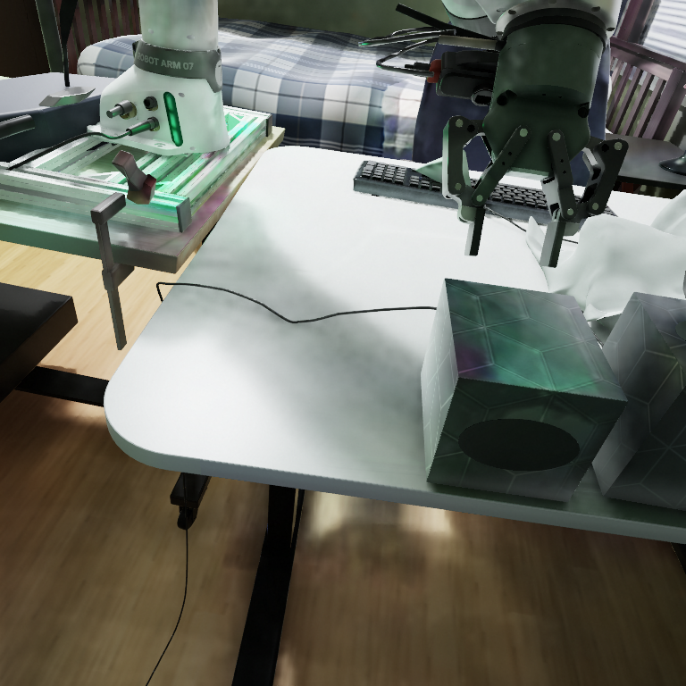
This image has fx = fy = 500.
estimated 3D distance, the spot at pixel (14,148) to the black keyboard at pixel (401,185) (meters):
0.584
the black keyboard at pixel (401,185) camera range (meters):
0.854
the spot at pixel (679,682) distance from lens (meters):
0.970
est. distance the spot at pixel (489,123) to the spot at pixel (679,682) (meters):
1.142
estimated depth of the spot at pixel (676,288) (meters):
0.564
